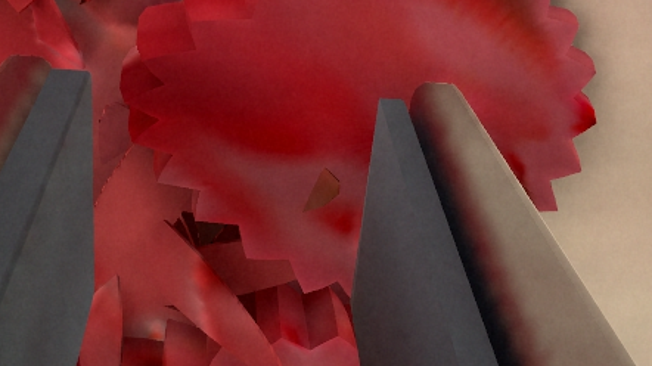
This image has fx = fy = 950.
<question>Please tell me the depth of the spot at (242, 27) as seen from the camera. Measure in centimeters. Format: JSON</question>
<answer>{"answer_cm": 8.3}</answer>
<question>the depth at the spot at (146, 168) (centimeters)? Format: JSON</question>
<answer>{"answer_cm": 10.0}</answer>
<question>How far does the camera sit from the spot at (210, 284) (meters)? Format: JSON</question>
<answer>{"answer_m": 0.103}</answer>
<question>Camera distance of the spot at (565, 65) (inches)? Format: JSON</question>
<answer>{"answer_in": 3.8}</answer>
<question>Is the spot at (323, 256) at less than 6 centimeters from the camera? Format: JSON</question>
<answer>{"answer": false}</answer>
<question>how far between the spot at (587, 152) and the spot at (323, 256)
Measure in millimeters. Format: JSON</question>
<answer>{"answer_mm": 36}</answer>
